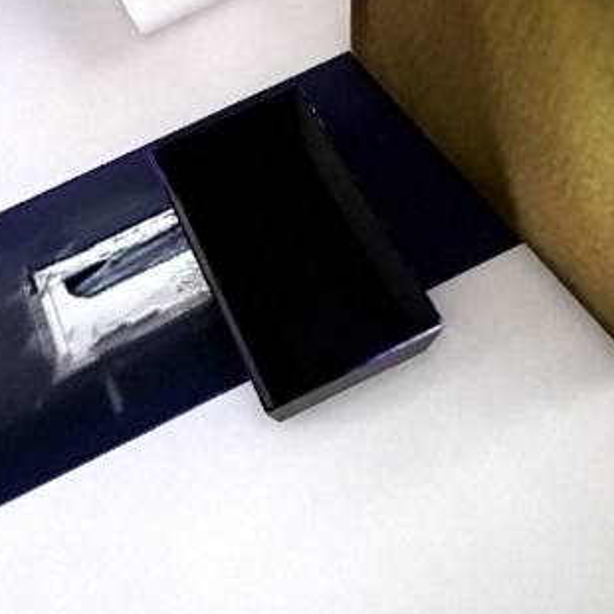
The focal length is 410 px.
- line length the black box @ x=302, y=232 to the spot at pixel x=490, y=193: 12.5 cm.
- camera depth of the black box @ x=302, y=232: 28.8 cm.
- range offset the spot at pixel x=2, y=76 behind the spot at pixel x=470, y=240: 8.5 cm.
- depth to the spot at pixel x=498, y=34: 21.9 cm.
- the spot at pixel x=436, y=36 distance to camera: 25.6 cm.
- camera range to the spot at pixel x=309, y=426: 24.1 cm.
